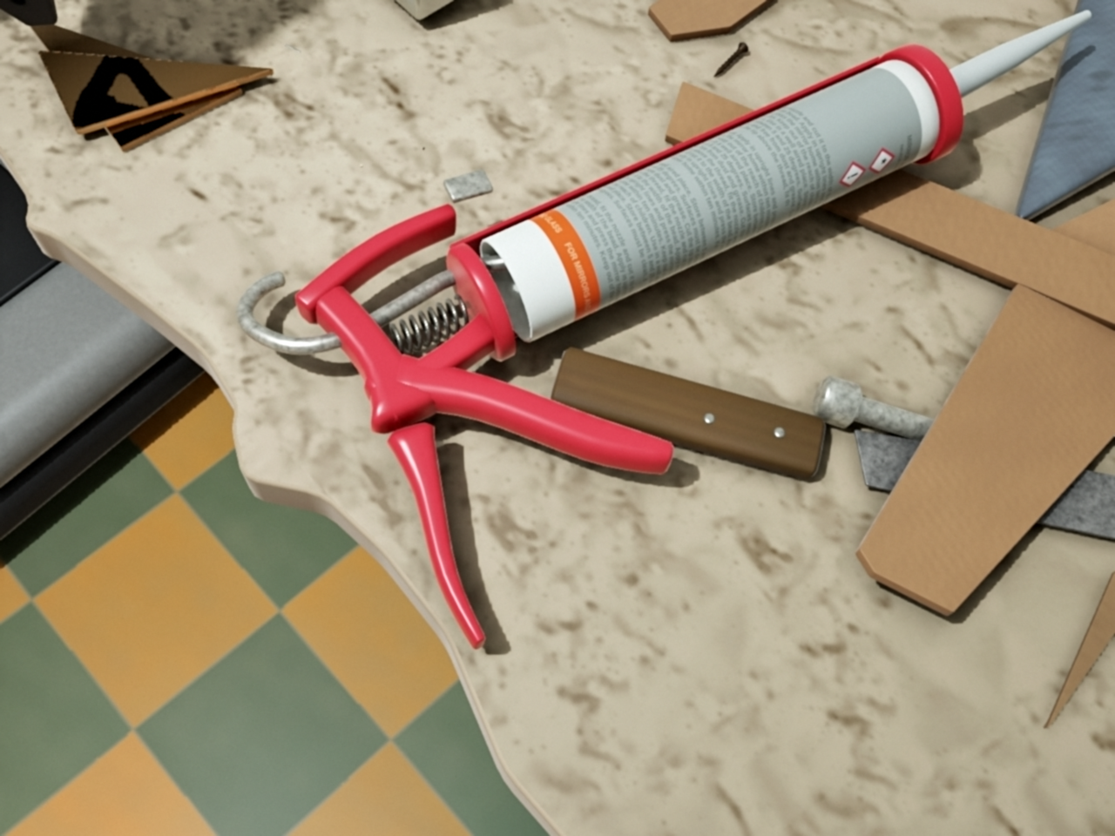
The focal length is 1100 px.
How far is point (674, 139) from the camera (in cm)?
53.7
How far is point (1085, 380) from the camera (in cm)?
48.8
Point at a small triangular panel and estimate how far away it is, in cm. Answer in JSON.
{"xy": [132, 87], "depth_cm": 52.3}
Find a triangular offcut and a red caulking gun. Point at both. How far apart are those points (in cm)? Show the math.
Triangular offcut: pixel (136, 126), depth ≈ 51.9 cm
Red caulking gun: pixel (778, 158), depth ≈ 47.2 cm
Difference across the image ≈ 29.6 cm
Depth difference = 51.9 - 47.2 = 4.7 cm
Total distance = √(difference across the image² + depth difference²) = √(29.6² + 4.7²) = 30.0 cm
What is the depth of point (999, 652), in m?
0.44
